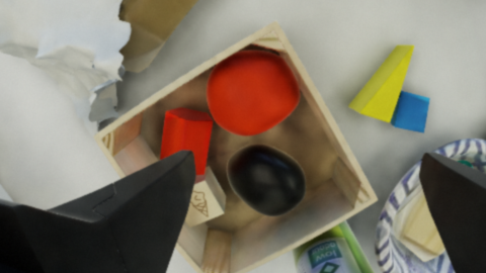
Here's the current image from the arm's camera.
Query: Which direction, up or down in its own view, must the hand go to point right at the white crumpled paper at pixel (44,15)?
Result: Up.
Query: Figure out if the end effector must move up or down in its own image frame to point at pixel (90,182).
Result: Down.
Query: Pixel (394,0): lateral and vertical shift needed to align the TCP?
Result: 7.8 cm right and 5.4 cm up.
Query: Should the hand be moved left or right to match up with the yellow block located at (383,96)?
Result: Right.
Query: What's the depth to the white crumpled paper?
Result: 16.3 cm.
Query: Do I correct left or right to get aligned with the white crumpled paper?
Result: Left.
Query: What's the approach-axis offset to the yellow block located at (383,96) from the fingertips?
Result: 11.9 cm.
Query: distance left right from fingers to pixel (90,182)?
Result: 17.5 cm left.
